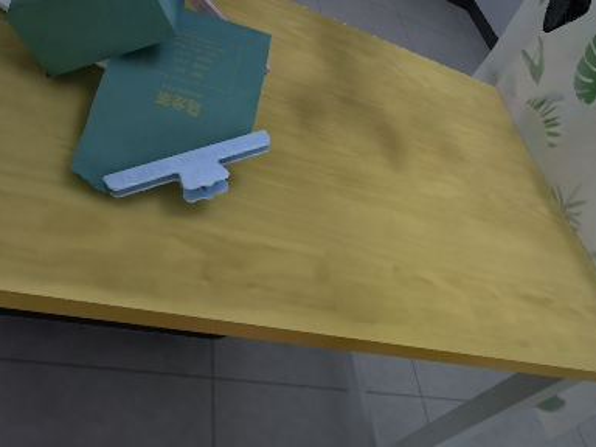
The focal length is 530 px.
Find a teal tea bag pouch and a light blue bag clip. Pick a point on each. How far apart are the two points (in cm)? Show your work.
Teal tea bag pouch: pixel (174, 93), depth ≈ 48.7 cm
Light blue bag clip: pixel (208, 177), depth ≈ 45.8 cm
Offset across the image ≈ 8.7 cm
Depth offset = 48.7 - 45.8 = 2.9 cm
Distance = √(offset across the image² + depth offset²) = √(8.7² + 2.9²) = 9.2 cm
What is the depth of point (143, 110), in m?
0.473
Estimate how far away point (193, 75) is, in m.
0.502
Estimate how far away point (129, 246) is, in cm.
43.4
